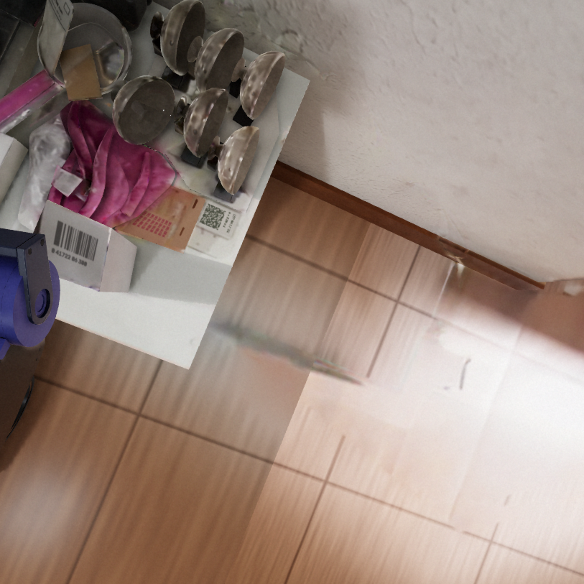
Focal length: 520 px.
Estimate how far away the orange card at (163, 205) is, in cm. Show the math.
Physical size: about 9.0 cm
Endpoints: (149, 241), (171, 186)
Apparent size = sqrt((171 - 149)^2 + (241 - 186)^2) = 59 px
Depth = focal length * physical size / apparent size = 520 * 9.0 / 59 = 79.3 cm
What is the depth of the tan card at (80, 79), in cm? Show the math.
Physical size: about 7.0 cm
Endpoints: (74, 48), (85, 99)
Apparent size = sqrt((85 - 74)^2 + (99 - 48)^2) = 52 px
Depth = focal length * physical size / apparent size = 520 * 7.0 / 52 = 70.0 cm
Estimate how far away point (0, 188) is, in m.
0.725
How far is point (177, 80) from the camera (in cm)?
78.0
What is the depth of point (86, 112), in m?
0.733
